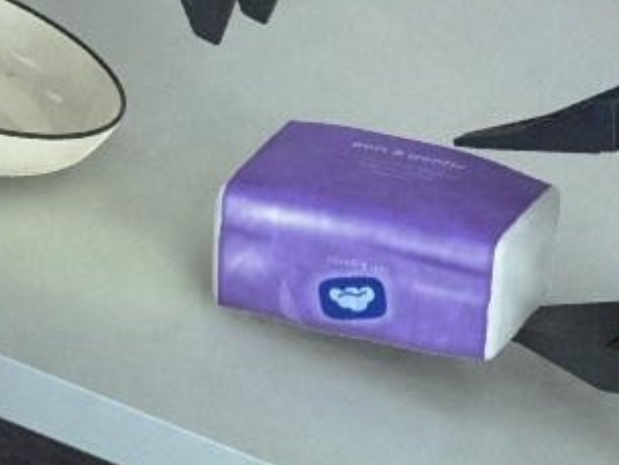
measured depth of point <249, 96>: 2.41 meters
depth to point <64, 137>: 2.18 meters
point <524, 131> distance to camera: 2.15 meters
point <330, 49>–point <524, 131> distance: 0.38 meters
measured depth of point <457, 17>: 2.64 meters
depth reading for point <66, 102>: 2.28 meters
